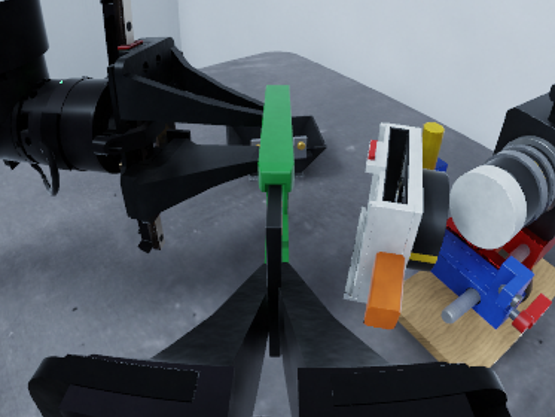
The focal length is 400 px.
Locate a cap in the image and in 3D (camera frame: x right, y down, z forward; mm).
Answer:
[490, 207], at (135, 2, 232)

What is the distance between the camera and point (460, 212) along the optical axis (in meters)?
0.256

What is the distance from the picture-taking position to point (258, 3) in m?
0.989

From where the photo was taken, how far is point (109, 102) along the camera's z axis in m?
0.212

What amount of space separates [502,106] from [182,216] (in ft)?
1.703

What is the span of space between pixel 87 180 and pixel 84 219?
8.2 cm

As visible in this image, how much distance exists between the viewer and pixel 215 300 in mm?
378

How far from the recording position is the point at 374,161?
0.686 ft

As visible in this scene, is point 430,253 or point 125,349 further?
point 125,349

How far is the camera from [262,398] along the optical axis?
0.303 metres

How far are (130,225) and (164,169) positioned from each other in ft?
0.858

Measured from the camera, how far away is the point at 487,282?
25.8 cm

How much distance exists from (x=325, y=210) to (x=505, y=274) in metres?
0.268

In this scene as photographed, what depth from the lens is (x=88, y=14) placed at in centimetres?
121.3

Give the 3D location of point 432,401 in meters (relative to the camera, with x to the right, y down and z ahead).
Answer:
(0.022, 0.029, 0.051)

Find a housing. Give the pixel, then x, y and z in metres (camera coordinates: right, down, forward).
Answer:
[383, 255], at (0.055, 0.025, 0.205)

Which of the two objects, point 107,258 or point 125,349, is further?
point 107,258

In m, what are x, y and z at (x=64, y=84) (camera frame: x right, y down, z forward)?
(-0.127, -0.071, 0.208)
